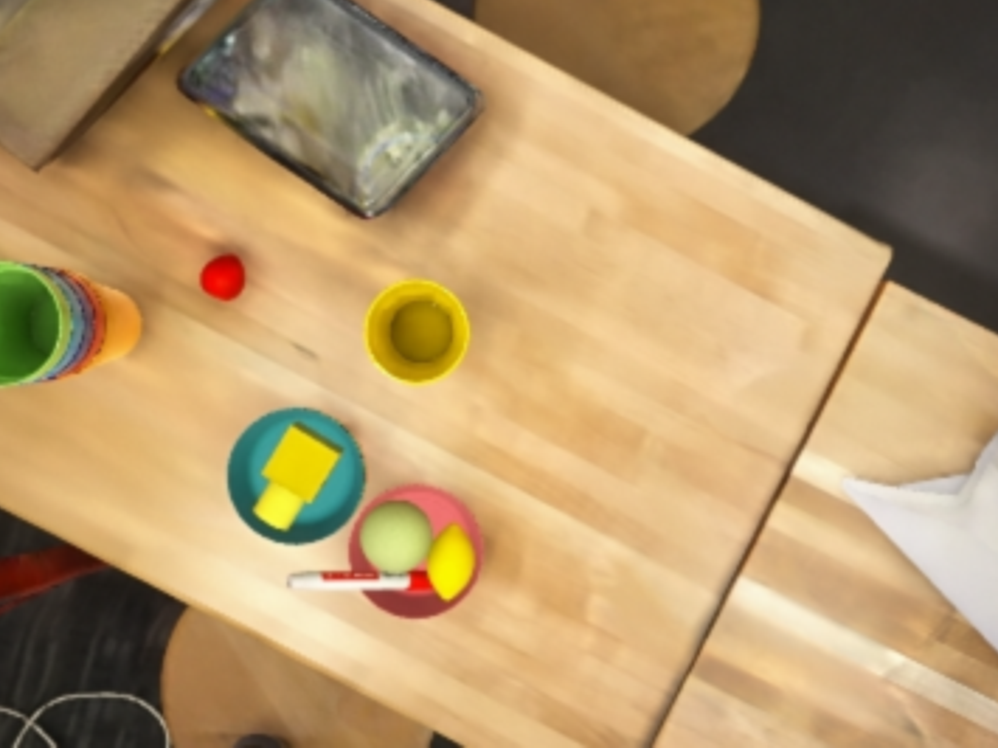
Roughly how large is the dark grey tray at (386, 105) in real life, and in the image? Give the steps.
Real span: about 21.2 cm
Opposite edges: (236, 22), (433, 163)
Span in pixels = sqrt((433 - 236)^2 + (163 - 22)^2) = 242 px
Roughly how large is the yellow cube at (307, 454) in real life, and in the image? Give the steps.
Real span: about 5.7 cm
Opposite edges: (286, 489), (320, 433)
Span in pixels = sqrt((320 - 286)^2 + (489 - 433)^2) = 66 px
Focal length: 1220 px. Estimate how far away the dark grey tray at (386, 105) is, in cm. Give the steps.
Depth = focal length * real span / span in pixels = 1220 * 21.2 / 242 = 106.9 cm
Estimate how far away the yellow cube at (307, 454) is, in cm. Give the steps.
Depth = focal length * real span / span in pixels = 1220 * 5.7 / 66 = 105.4 cm
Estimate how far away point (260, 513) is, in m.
1.07
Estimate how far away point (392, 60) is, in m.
1.07
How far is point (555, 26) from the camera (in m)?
1.44
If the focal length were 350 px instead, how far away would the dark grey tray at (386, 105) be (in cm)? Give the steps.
Depth = focal length * real span / span in pixels = 350 * 21.2 / 242 = 30.7 cm
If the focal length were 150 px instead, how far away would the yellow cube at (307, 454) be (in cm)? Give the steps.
Depth = focal length * real span / span in pixels = 150 * 5.7 / 66 = 13.0 cm
